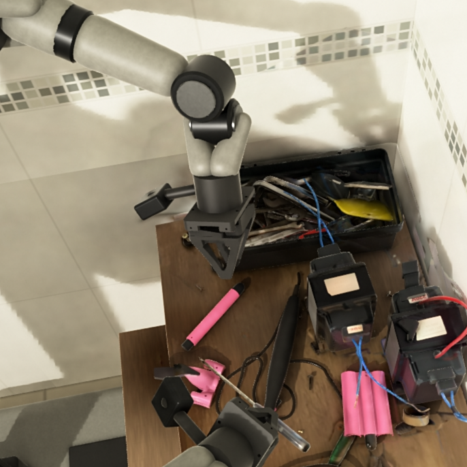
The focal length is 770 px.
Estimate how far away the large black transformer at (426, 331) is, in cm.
120.7
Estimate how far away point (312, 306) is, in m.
1.24
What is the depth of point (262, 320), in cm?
131.8
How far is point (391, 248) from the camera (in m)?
1.39
